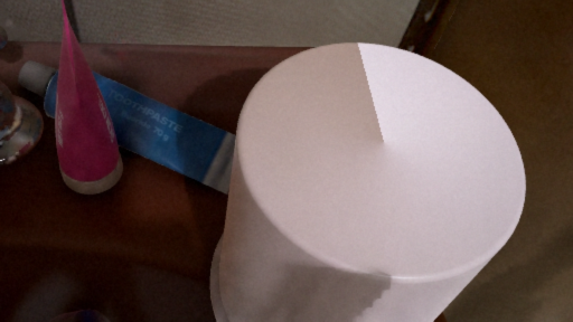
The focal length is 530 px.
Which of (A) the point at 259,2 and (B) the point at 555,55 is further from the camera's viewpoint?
(B) the point at 555,55

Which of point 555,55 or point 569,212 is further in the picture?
point 569,212

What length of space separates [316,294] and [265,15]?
0.202 meters

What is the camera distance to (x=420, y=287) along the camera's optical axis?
0.143 meters

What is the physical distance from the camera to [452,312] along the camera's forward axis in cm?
93.4

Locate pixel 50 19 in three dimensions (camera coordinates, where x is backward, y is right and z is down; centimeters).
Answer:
(-29.6, -13.3, -8.0)

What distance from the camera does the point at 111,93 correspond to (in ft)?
0.920

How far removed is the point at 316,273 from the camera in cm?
14.6

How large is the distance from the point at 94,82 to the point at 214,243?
96 millimetres

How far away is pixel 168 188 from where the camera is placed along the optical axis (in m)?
0.279

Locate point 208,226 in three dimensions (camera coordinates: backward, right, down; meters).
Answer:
(-0.270, -0.040, 0.034)

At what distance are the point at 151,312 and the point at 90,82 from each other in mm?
136

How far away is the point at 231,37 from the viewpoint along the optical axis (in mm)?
324

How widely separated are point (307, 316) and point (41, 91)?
194 mm

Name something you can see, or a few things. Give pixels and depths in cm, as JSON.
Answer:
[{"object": "pink tube", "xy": [76, 139], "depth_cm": 22.7}, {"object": "pink brush holder", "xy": [348, 166], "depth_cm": 15.8}]

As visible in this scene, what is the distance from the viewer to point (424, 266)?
0.464ft

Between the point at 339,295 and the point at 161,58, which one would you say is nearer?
the point at 339,295

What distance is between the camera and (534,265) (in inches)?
30.42
